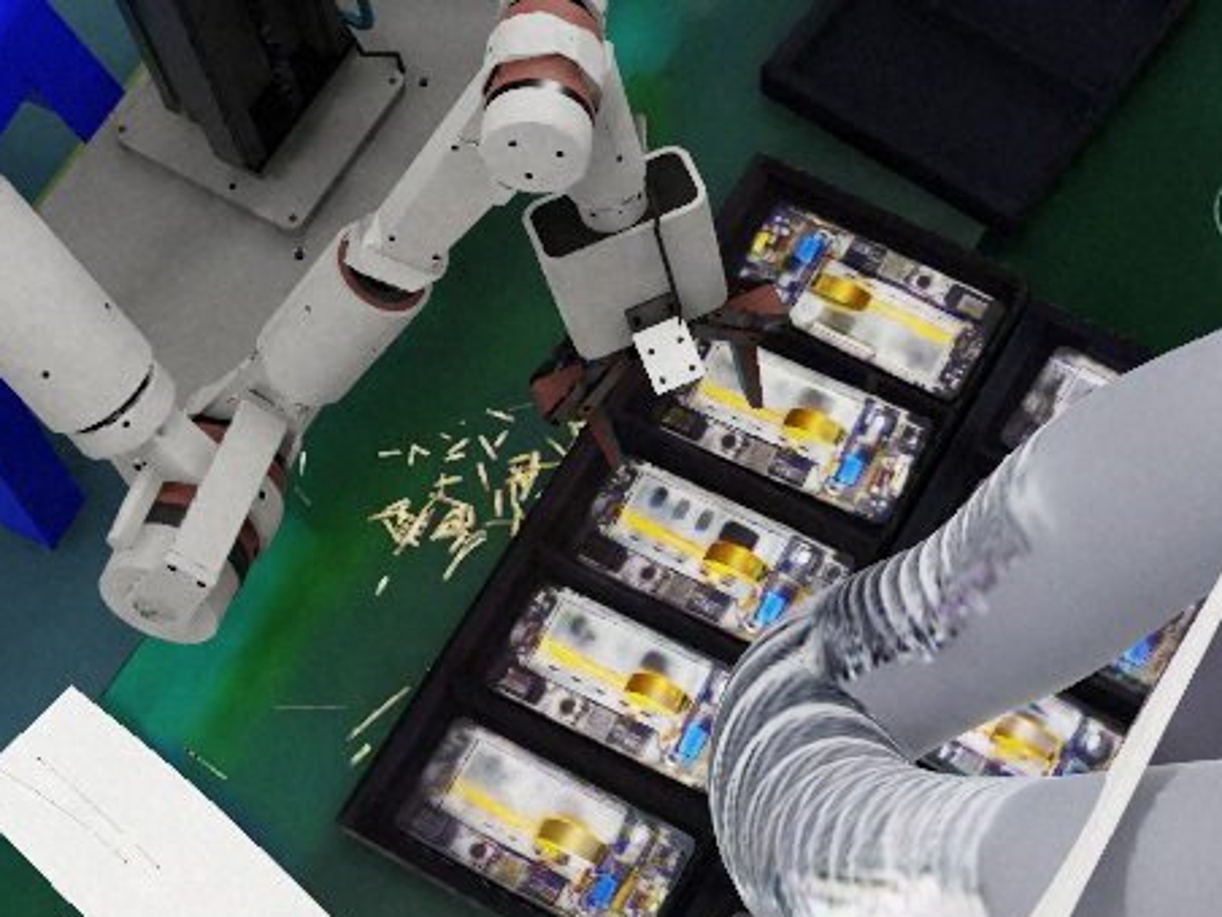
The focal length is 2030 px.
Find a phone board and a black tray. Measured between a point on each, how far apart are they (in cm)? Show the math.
Phone board: pixel (485, 831), depth ≈ 113.9 cm
Black tray: pixel (1001, 401), depth ≈ 116.8 cm
Offset in the image plane ≈ 38.4 cm
Depth offset = 116.8 − 113.9 = 2.9 cm
Distance = √(offset in the image plane² + depth offset²) = √(38.4² + 2.9²) = 38.5 cm
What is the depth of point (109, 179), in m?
1.680
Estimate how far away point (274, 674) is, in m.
1.192
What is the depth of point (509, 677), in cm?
116.5
